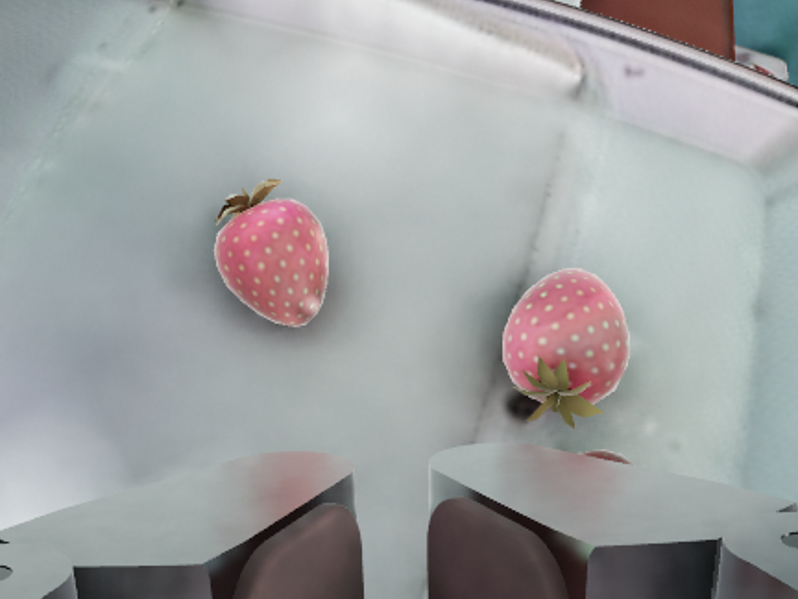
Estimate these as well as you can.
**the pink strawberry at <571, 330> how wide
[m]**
0.030 meters.

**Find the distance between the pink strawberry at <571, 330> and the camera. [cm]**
16.3 centimeters.

